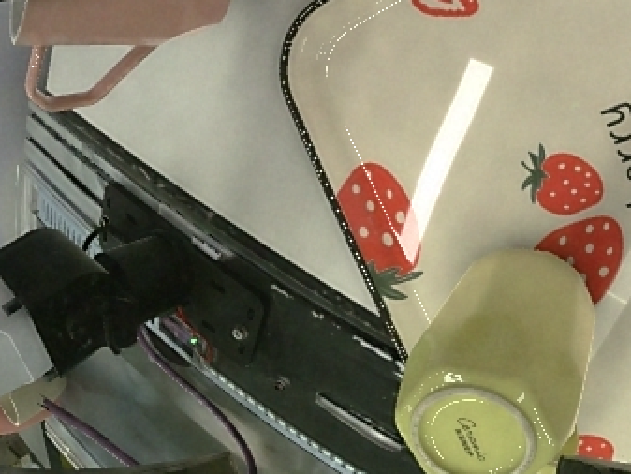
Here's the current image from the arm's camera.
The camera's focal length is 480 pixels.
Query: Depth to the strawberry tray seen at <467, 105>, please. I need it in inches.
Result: Somewhere near 9.3 inches.
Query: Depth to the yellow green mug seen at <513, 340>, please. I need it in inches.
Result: Somewhere near 6.2 inches.
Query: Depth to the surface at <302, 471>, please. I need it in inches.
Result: Somewhere near 15.1 inches.
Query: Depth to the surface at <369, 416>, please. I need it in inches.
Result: Somewhere near 12.8 inches.
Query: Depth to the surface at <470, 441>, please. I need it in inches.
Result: Somewhere near 6.3 inches.
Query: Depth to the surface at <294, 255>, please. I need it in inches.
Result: Somewhere near 12.8 inches.
